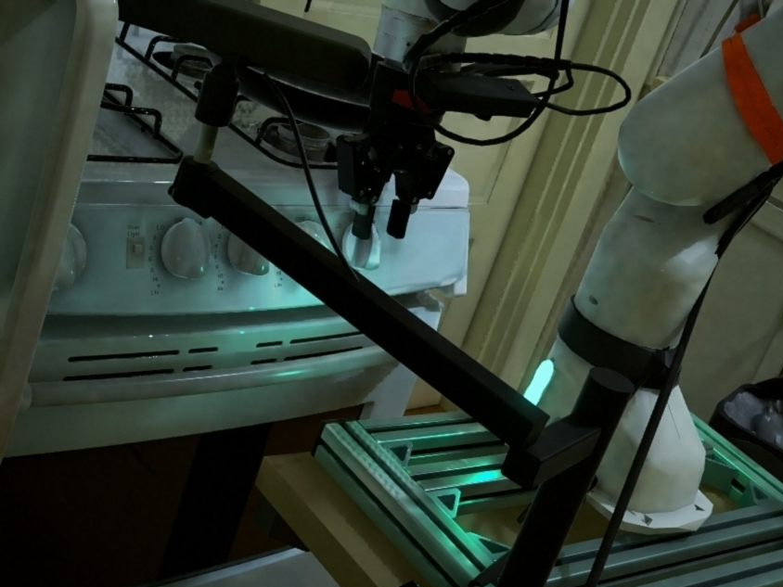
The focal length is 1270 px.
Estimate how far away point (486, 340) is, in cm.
285.6
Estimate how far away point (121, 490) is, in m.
1.253
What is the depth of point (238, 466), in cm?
135.7
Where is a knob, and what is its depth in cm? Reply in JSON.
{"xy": [193, 245], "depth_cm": 113.4}
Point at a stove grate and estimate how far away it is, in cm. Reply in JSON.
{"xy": [121, 108], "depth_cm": 117.4}
